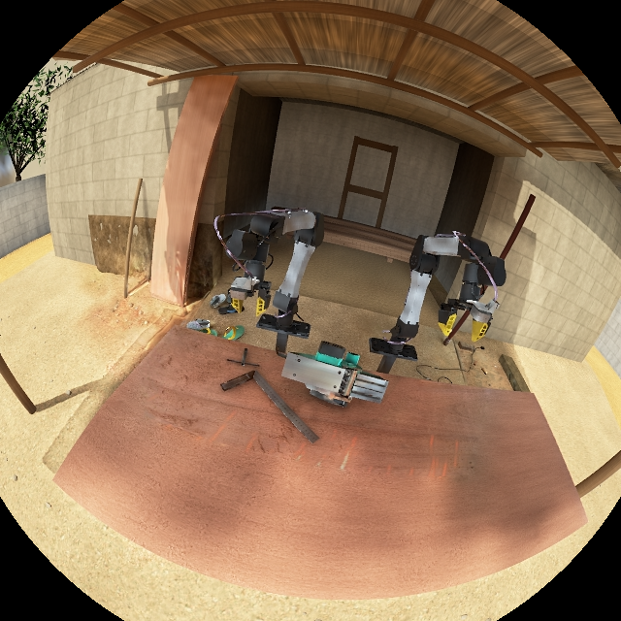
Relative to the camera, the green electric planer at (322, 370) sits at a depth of 68.6 centimetres.
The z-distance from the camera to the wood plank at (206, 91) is 127.4 centimetres.
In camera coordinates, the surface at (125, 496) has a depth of 32.8 centimetres.
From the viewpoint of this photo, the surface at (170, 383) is 64.5 centimetres away.
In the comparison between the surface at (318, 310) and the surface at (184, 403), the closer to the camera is the surface at (184, 403).
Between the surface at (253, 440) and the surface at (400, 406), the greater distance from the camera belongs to the surface at (400, 406).
